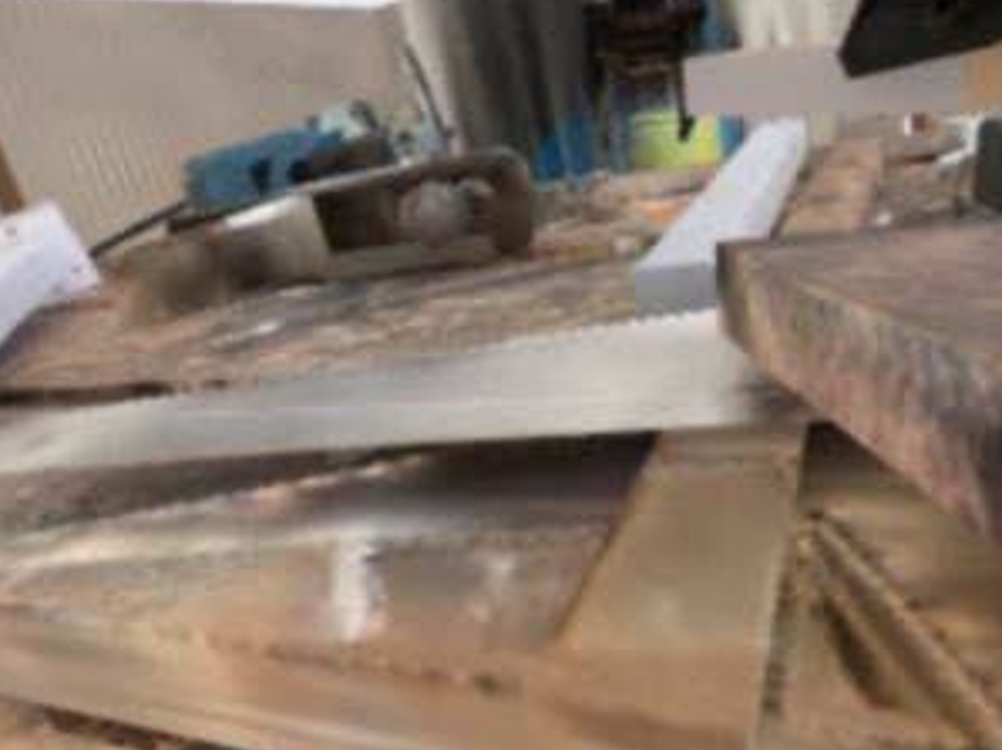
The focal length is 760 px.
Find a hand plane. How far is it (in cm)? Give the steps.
Location: (472, 206)
Edge pixels: (101, 277), (534, 193)
Size in pixels = sqrt((534 - 101)^2 + (277 - 193)^2) = 441 px
Real size: about 25.8 cm
Depth = focal length * real size / size in pixels = 760 * 25.8 / 441 = 44.5 cm
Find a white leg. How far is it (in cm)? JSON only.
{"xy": [8, 280], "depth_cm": 47.5}
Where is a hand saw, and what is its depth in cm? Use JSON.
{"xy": [435, 408], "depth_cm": 18.3}
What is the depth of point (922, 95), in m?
0.145
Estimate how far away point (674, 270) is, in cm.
24.0
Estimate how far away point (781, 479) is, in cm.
13.9
